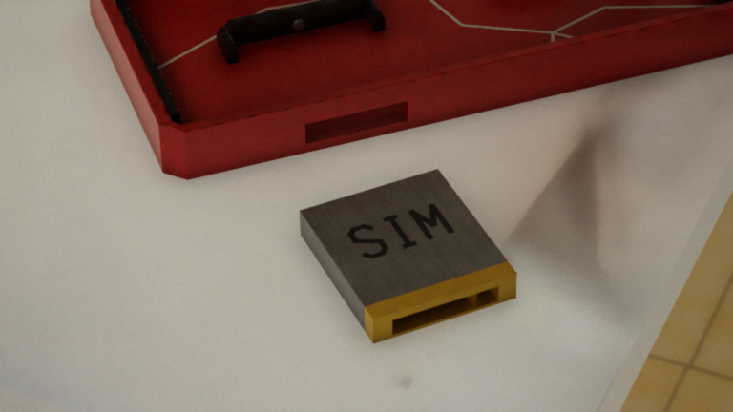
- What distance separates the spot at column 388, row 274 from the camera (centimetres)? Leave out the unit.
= 57.9
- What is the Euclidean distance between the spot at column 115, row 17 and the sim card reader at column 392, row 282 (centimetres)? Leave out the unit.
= 12.2
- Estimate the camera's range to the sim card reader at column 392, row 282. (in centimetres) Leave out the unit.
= 57.7
